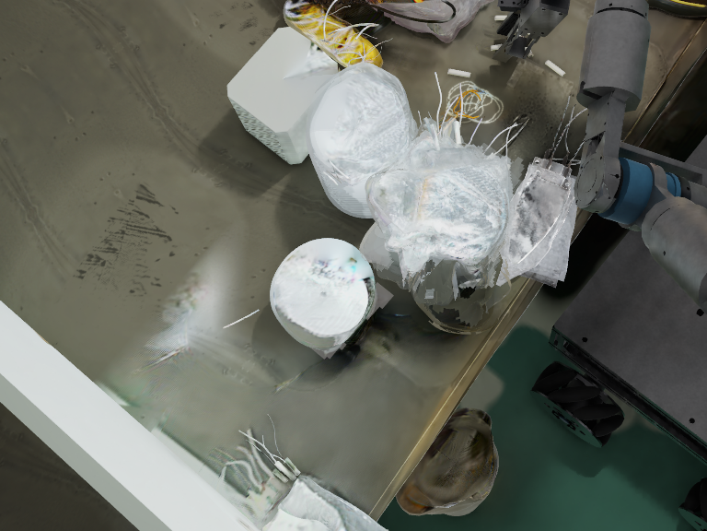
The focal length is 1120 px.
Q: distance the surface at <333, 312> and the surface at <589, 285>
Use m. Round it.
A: 0.7 m
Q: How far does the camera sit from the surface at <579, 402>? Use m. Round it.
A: 2.2 m
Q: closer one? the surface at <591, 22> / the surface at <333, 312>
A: the surface at <591, 22>
